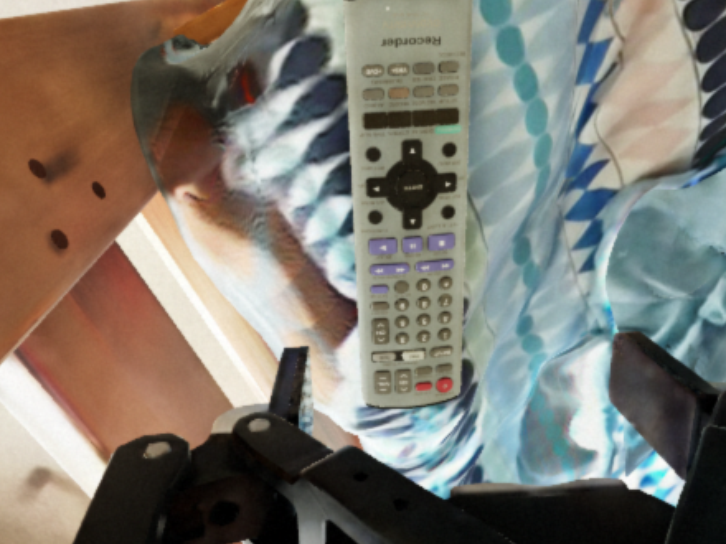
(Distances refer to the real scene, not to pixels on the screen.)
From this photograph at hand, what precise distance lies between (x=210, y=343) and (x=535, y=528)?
120.0cm

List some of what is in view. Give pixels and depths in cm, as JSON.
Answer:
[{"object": "remote control", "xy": [410, 325], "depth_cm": 27.5}]

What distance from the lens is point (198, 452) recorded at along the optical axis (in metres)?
0.11

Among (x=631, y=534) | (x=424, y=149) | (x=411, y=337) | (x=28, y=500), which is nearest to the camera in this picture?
(x=631, y=534)

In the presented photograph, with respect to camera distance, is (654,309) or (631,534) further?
(654,309)

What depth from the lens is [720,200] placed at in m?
0.37

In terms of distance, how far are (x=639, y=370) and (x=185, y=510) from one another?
0.365 ft

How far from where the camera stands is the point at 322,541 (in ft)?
0.30

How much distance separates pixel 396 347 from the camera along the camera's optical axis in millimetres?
279

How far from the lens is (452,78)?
234 millimetres

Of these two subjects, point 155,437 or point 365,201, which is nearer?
point 155,437

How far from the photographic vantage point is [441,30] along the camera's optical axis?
226mm

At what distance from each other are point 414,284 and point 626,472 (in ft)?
1.11

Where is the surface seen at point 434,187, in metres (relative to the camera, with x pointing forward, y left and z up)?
(0.248, -0.031, 0.037)

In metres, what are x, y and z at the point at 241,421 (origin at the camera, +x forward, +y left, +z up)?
(0.114, 0.024, -0.029)

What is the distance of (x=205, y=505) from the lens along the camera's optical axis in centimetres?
10.7

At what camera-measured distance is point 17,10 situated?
93.4 centimetres

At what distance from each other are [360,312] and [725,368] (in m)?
0.32
